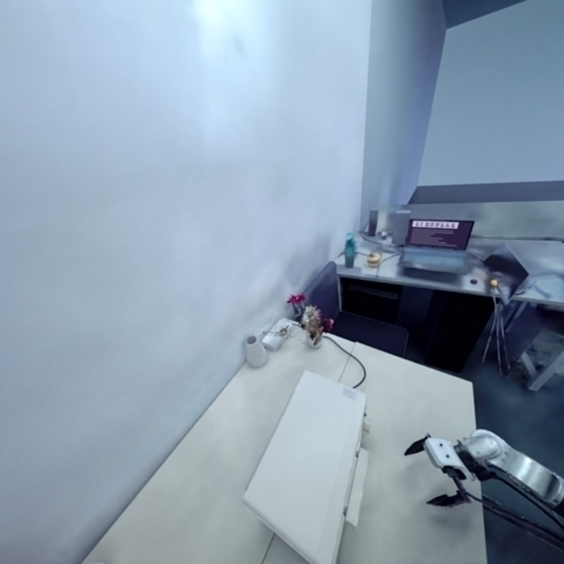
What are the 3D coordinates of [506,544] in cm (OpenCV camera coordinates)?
(94.6, 110.5, 87.2)

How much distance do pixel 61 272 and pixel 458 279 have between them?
5.278 ft

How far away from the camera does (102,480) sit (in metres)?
0.519

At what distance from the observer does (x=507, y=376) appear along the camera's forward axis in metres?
1.405

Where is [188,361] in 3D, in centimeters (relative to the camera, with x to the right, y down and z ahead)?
(-29.7, 25.1, 65.9)

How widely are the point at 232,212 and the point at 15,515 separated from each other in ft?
2.679

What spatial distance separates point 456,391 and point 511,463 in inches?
12.27

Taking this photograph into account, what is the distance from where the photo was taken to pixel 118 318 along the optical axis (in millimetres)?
475

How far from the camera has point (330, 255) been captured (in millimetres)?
1481

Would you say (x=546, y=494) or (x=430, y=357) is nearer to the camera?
(x=546, y=494)

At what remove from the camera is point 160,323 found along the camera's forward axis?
0.559 metres

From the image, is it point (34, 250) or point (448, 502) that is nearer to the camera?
point (34, 250)

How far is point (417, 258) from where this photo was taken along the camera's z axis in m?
1.371

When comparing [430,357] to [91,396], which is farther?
[430,357]

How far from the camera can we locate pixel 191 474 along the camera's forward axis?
0.602m

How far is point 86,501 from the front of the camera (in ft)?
1.634

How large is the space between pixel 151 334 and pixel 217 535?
1.667 feet
